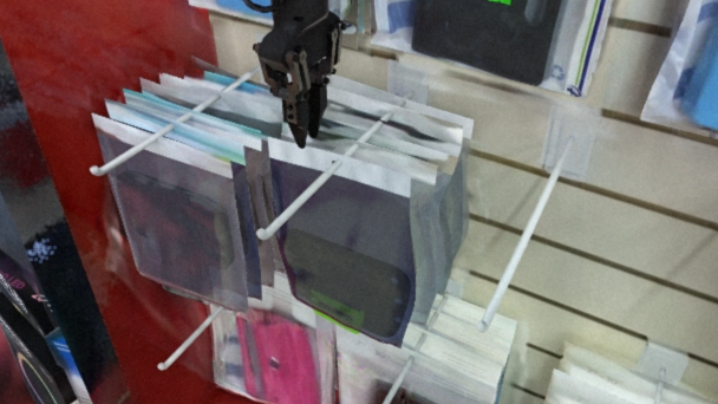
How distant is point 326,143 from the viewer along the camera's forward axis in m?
0.643

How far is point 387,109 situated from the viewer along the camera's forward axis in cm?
67.0

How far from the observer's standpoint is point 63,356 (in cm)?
118.4

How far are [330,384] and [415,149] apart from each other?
560 millimetres

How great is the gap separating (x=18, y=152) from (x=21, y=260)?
102.6 cm

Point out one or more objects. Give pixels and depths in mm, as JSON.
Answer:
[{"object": "flat packet", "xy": [170, 209], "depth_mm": 697}]

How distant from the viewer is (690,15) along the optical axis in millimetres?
468

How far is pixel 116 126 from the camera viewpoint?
673 mm

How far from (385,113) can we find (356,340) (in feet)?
1.069

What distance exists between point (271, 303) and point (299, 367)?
0.144m

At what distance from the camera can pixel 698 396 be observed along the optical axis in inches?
28.37

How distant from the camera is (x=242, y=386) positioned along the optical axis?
1.093 meters

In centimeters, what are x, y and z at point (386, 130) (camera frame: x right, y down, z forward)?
(3.3, -7.9, 65.5)

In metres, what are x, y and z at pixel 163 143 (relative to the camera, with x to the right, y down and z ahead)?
(-0.199, -0.063, 0.648)

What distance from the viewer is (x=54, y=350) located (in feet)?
3.906
